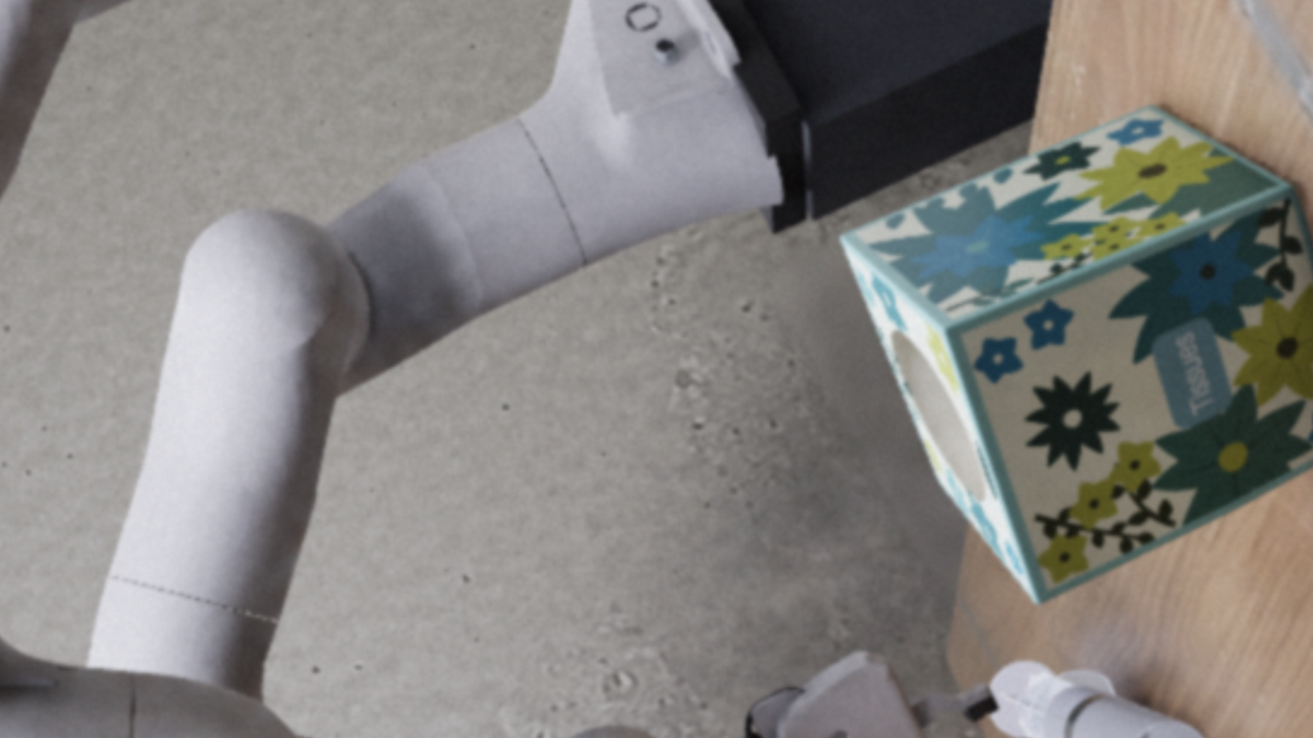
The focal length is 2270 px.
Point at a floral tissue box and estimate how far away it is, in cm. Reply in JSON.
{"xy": [1068, 435], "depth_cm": 75.3}
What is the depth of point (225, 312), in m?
1.369
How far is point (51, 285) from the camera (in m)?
2.046
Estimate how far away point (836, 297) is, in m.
2.055
